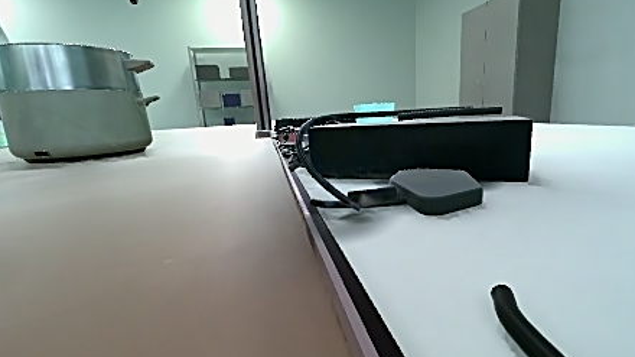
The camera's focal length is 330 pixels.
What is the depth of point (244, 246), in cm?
18.8
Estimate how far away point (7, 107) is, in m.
0.593
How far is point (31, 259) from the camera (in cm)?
18.7
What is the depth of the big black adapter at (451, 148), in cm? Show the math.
Physical span: about 20.8 cm
Edges: (307, 148), (531, 148)
Span in pixels = 531 - 307 = 224 px
Distance from the camera = focal length * physical span / span in pixels = 330 * 20.8 / 224 = 30.6 cm
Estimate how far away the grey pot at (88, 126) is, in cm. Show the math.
Physical span: about 13.4 cm
Edges: (69, 89), (69, 161)
Span in pixels = 161 - 89 = 72 px
Distance from the camera = focal length * physical span / span in pixels = 330 * 13.4 / 72 = 61.4 cm
